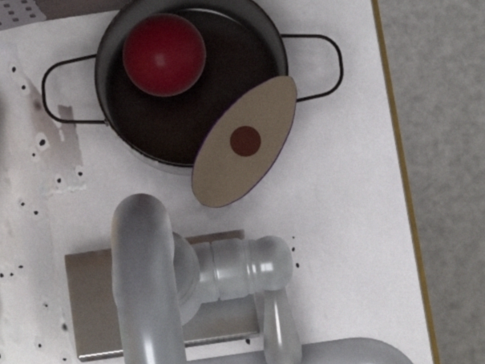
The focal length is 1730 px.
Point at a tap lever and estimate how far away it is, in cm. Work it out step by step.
Location: (286, 354)
Opposite edges: (263, 332), (297, 329)
Apparent size = √((297 − 263)² + (332 − 329)²) = 34 px
Actual size ≈ 1.5 cm
Distance from the camera = focal length × actual size / apparent size = 1730 × 1.5 / 34 = 76.3 cm
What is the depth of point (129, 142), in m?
0.78
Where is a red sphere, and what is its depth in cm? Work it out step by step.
Location: (179, 61)
Opposite edges: (122, 54), (205, 54)
Apparent size = 205 − 122 = 83 px
Actual size ≈ 3.8 cm
Distance from the camera = focal length × actual size / apparent size = 1730 × 3.8 / 83 = 79.2 cm
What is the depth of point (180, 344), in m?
0.53
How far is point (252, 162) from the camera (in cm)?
75.5
